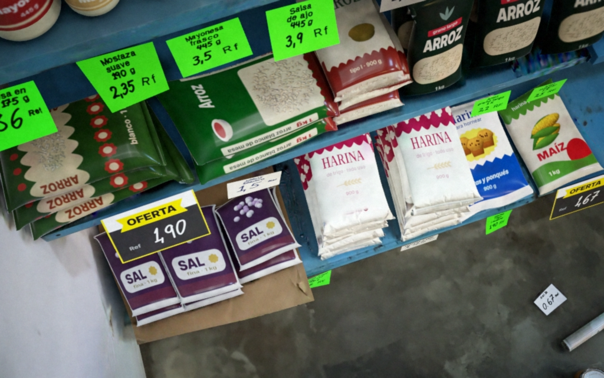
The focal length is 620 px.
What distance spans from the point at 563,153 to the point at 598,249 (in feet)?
0.995

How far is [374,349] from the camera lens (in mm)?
1446

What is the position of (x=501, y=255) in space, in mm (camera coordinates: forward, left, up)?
(1517, -492, -163)

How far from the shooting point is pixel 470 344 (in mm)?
1445

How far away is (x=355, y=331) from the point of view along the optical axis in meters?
1.461

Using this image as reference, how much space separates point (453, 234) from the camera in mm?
1538

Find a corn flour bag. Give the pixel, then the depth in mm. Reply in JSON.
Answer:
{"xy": [547, 147], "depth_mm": 1382}

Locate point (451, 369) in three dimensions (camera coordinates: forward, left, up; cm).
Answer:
(142.6, -34.6, -41.7)

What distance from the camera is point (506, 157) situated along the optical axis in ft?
4.485

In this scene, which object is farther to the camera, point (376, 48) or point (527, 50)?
point (527, 50)

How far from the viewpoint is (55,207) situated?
0.910 metres

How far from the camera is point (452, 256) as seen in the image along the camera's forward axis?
1519mm

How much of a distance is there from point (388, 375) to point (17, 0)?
45.55 inches

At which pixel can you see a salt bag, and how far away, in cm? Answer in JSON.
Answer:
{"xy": [254, 240], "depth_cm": 126.8}

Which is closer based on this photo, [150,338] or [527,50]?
[527,50]

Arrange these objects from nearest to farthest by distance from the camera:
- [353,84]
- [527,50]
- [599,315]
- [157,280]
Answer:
[353,84], [527,50], [157,280], [599,315]

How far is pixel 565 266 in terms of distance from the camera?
1.503m

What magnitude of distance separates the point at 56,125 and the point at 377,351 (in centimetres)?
90.2

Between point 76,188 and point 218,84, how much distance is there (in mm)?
259
